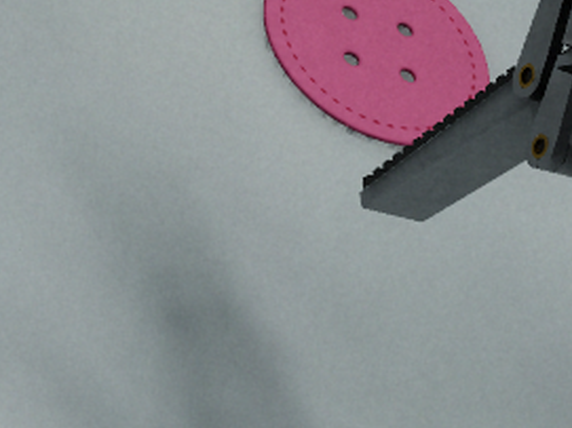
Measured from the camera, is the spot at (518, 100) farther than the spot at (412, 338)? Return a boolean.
False
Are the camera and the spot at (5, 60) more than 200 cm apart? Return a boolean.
False
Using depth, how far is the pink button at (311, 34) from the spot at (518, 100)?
Roughly 24.3 cm.
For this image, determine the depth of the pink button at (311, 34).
Roughly 93.4 cm.
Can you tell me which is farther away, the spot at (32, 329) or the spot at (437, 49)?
The spot at (437, 49).
